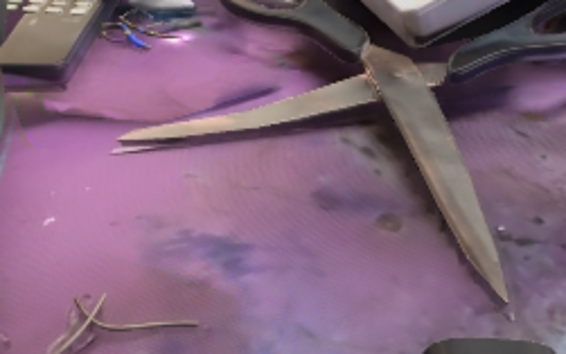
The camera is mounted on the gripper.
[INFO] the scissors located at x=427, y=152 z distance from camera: 260 mm
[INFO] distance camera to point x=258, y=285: 220 mm
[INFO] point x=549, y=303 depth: 216 mm
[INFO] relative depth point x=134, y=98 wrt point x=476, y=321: 92 mm
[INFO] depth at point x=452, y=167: 255 mm
